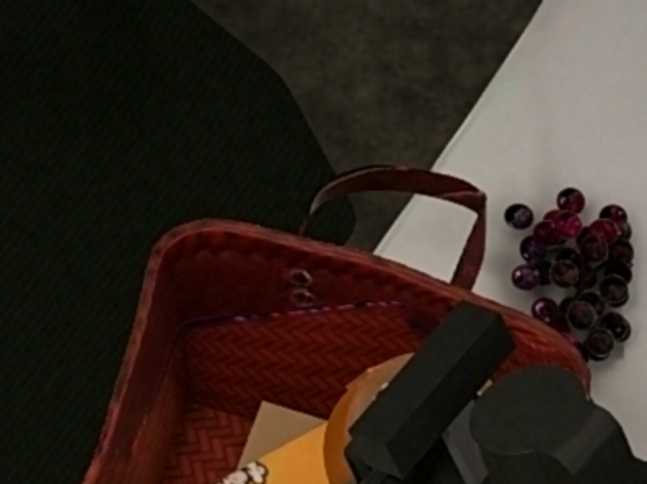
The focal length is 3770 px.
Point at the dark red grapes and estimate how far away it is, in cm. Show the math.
Position in the image: (561, 228)
Edge pixels: (535, 224), (625, 304)
Apparent span = √((625 - 535)² + (304 - 224)²) = 120 px
True span ≈ 7.2 cm
Distance from the camera = focal length × true span / apparent span = 3770 × 7.2 / 120 = 226.2 cm
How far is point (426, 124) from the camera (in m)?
3.112
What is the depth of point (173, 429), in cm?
221.0
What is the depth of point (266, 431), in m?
2.177
